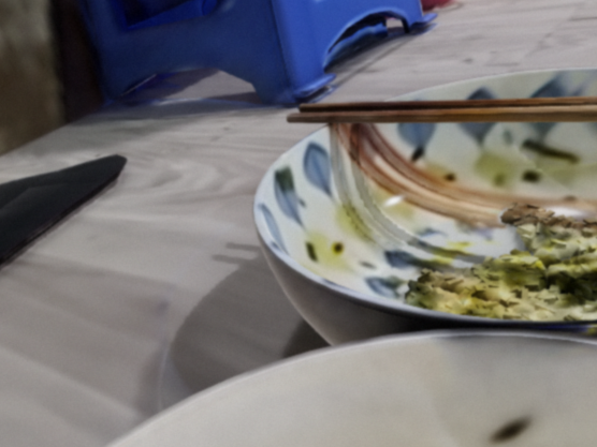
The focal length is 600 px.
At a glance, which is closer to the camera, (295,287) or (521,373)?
(521,373)

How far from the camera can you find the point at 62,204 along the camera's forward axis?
1.390 feet

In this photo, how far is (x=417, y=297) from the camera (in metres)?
0.237

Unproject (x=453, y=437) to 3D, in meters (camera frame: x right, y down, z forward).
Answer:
(0.038, 0.052, 0.145)

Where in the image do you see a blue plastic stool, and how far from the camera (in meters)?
(282,60), 0.533 meters

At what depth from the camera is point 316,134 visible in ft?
0.896

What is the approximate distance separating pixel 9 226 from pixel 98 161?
109mm

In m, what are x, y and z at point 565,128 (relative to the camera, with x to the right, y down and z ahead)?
(0.126, -0.045, 0.285)

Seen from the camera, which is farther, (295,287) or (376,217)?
(376,217)

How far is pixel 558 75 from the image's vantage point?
0.918 ft

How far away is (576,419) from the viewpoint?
0.134 m

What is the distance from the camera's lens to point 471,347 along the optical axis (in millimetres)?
137

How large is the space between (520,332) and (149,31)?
1.866 ft

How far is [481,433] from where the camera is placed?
14.3 cm

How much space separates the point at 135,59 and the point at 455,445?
592 millimetres

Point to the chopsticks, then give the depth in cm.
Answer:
[478,114], 24.0 cm

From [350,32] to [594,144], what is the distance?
0.432 meters

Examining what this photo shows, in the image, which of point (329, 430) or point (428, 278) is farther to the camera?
point (428, 278)

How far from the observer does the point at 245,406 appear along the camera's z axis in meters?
0.140
